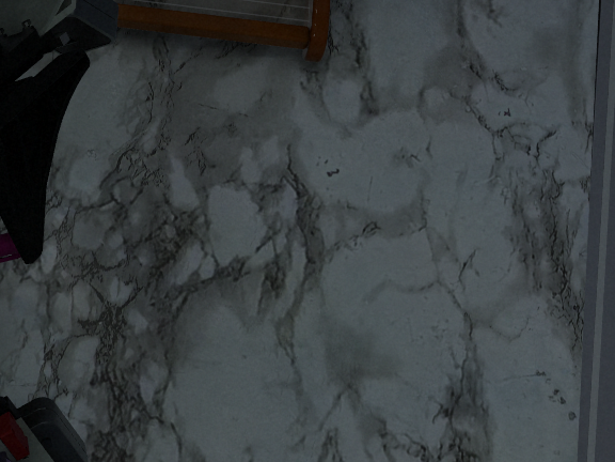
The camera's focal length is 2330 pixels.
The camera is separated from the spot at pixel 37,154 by 1.26 meters.
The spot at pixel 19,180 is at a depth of 1.24 meters.
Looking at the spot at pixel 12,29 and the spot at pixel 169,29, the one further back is the spot at pixel 169,29.
